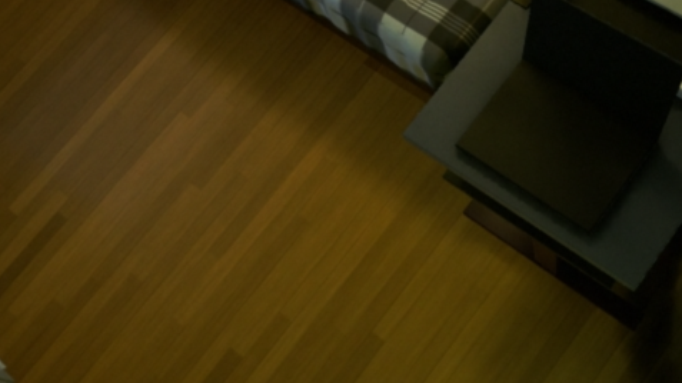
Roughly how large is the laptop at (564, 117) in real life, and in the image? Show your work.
Actual span ~ 40.6 cm
Opposite edges: (524, 192), (615, 27)
Apparent span = sqrt((615 - 524)**2 + (192 - 27)**2) = 188 px
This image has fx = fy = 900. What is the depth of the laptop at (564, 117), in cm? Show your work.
Depth = focal length * actual span / apparent span = 900 * 40.6 / 188 = 194.4 cm
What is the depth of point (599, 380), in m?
2.644
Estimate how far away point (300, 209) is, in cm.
304.7
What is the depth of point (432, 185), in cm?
298.9
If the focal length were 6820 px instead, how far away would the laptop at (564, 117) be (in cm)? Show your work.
Depth = focal length * actual span / apparent span = 6820 * 40.6 / 188 = 1472.8 cm
